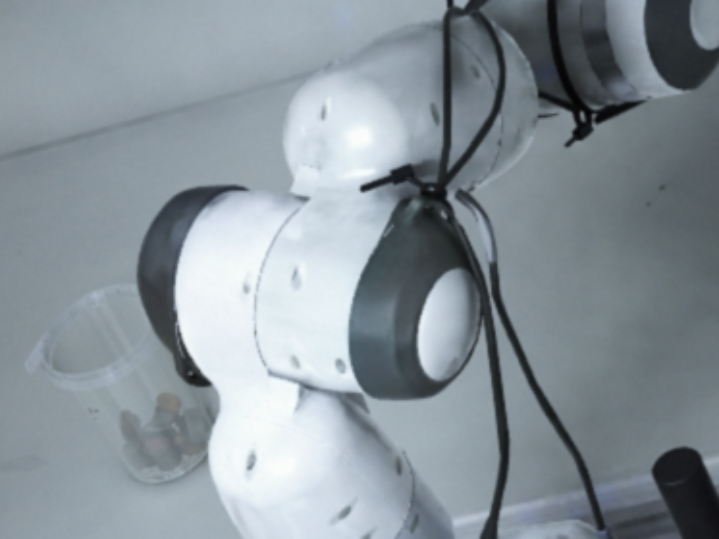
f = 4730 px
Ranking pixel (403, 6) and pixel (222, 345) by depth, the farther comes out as pixel (403, 6).
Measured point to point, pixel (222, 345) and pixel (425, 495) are seventeen centimetres apart.
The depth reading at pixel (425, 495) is two hundred eighty-nine centimetres.
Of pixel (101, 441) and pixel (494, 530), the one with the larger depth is pixel (101, 441).
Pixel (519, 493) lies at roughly three hundred forty-five centimetres from the camera.
